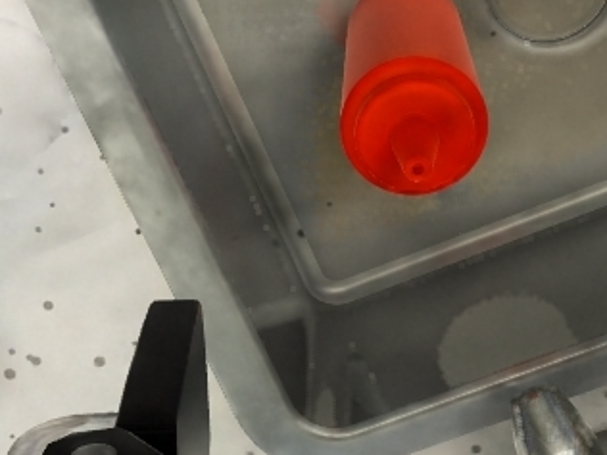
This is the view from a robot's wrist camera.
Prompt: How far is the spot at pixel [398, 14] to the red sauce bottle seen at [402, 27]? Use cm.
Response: 1.4 cm.

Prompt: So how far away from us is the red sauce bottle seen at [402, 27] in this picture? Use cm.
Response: 28.9 cm.

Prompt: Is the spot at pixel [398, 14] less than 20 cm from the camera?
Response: No.

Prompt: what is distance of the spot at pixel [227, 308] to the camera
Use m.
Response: 0.306 m.

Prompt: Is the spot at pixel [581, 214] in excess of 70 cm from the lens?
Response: No.

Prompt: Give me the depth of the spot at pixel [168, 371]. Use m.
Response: 0.133 m.

